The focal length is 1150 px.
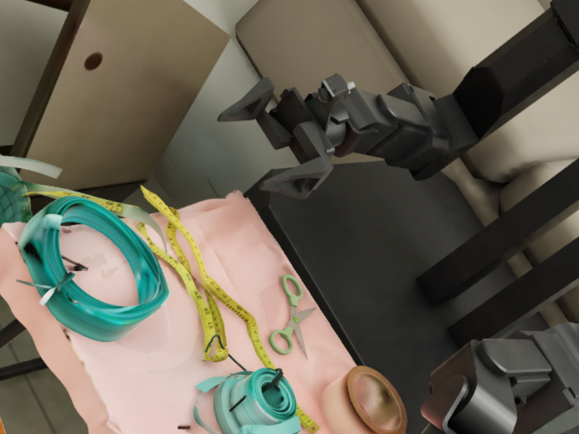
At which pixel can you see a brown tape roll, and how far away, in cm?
[347,386], 138.9 cm

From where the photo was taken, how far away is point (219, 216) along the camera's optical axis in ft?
4.927

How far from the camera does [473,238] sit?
1.796m

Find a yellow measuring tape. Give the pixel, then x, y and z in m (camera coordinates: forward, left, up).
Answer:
(212,317), at (1.353, 0.090, -0.118)

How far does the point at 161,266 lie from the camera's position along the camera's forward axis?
1.360 metres

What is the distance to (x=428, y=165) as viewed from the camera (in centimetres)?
173.7

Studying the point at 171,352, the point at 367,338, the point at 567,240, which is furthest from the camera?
the point at 567,240

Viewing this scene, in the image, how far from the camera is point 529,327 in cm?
204.1

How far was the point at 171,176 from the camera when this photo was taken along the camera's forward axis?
79.42 inches

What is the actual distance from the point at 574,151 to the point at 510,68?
2.371 feet

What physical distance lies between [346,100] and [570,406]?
0.473 m

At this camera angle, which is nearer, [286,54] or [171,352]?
[171,352]

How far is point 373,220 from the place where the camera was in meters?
1.880

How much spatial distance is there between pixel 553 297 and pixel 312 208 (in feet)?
1.284

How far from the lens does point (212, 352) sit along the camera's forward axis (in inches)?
52.43

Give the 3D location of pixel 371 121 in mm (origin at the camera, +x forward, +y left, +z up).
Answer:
(1463, -104, 121)

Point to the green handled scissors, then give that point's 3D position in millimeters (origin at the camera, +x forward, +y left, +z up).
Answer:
[293, 320], at (1467, -5, -132)

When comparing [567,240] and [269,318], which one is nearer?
[269,318]

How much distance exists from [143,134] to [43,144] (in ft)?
0.652

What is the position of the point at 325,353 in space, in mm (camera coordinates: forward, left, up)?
(1484, -47, -176)

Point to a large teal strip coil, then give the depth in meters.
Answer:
[49, 268], 1.186 meters
